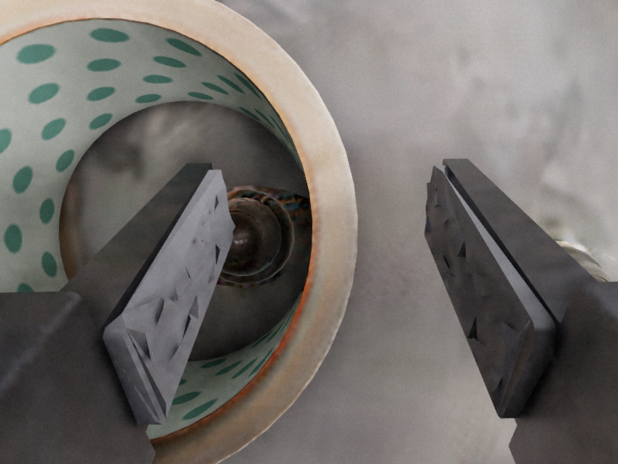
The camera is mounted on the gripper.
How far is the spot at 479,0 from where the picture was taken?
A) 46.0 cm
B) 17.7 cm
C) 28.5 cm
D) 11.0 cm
D
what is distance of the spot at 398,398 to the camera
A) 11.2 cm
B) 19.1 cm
A
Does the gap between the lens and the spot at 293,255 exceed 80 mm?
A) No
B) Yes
B
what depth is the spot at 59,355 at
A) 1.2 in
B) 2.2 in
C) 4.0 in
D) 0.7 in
A
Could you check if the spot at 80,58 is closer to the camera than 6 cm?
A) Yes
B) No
B
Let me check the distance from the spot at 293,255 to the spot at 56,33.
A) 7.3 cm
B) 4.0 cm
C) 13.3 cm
A
